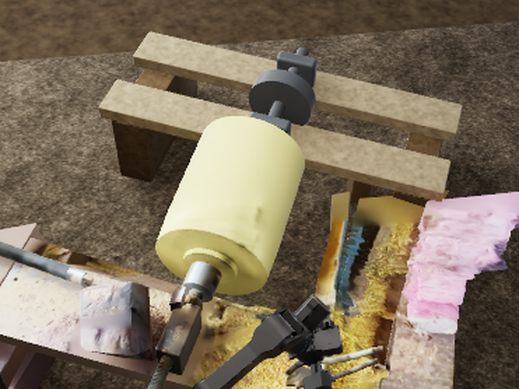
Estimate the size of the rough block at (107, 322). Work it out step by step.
Physical size ~ 17.9 cm
Opposite edges: (80, 324), (150, 320)
Size in pixels = sqrt((150 - 80)**2 + (324 - 320)**2) = 70 px
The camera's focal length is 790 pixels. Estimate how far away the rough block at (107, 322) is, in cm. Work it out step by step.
Distance from the camera = focal length * physical size / size in pixels = 790 * 17.9 / 70 = 202.0 cm
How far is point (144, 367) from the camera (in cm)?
208.5
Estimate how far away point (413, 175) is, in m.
2.60
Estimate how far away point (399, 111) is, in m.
2.80
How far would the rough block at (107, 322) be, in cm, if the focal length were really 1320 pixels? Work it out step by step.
Distance from the camera = focal length * physical size / size in pixels = 1320 * 17.9 / 70 = 337.5 cm
